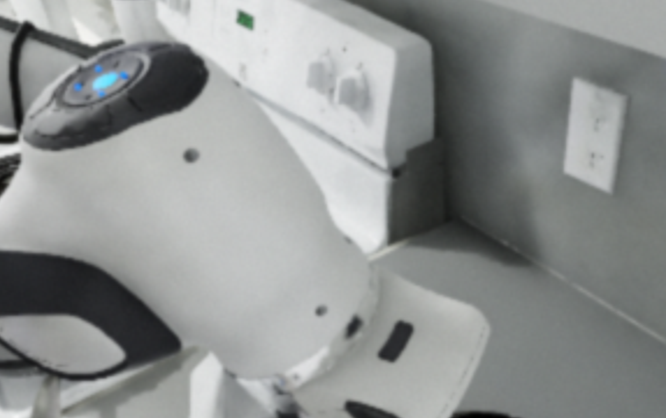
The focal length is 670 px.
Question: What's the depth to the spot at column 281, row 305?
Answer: Approximately 0.281 metres.

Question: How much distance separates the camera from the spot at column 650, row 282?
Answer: Approximately 0.726 metres.

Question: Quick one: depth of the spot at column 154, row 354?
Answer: Approximately 0.298 metres.

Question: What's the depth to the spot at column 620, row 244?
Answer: Approximately 0.748 metres.

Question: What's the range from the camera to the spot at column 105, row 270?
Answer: Approximately 0.278 metres.

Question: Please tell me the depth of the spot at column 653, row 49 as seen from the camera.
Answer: Approximately 0.278 metres.

